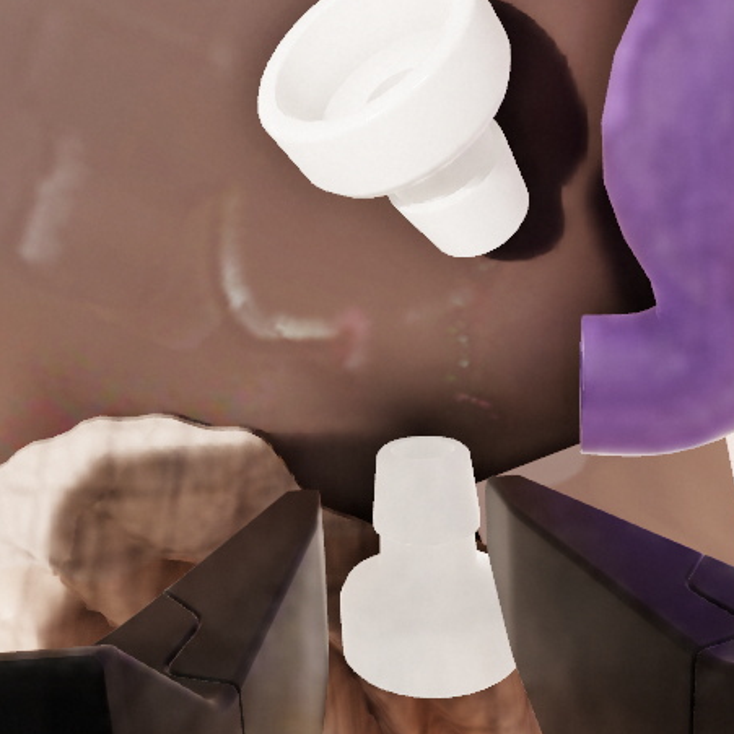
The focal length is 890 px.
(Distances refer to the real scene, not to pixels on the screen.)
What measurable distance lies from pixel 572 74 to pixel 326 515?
0.220 feet

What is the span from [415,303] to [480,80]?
0.041 metres

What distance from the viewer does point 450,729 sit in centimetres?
14.4

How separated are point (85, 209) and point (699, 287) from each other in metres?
0.069

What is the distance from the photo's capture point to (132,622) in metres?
0.070

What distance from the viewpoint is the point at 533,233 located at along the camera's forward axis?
0.373 ft

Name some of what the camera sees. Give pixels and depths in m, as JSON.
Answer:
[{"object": "white nozzle", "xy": [399, 596], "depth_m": 0.116}]

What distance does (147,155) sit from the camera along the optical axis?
0.101 m

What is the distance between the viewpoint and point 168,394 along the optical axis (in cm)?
11.7

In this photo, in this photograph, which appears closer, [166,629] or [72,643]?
[166,629]

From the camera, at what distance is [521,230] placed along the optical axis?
0.371ft

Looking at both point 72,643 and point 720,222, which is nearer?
point 720,222

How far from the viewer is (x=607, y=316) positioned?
11.2cm

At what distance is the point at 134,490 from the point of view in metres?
0.117

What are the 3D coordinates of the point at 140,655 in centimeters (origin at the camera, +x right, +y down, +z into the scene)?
(-1.6, 2.0, 6.4)

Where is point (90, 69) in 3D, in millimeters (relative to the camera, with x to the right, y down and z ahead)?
(-30, -33, 95)

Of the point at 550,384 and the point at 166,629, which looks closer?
the point at 166,629

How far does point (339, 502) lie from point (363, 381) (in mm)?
20
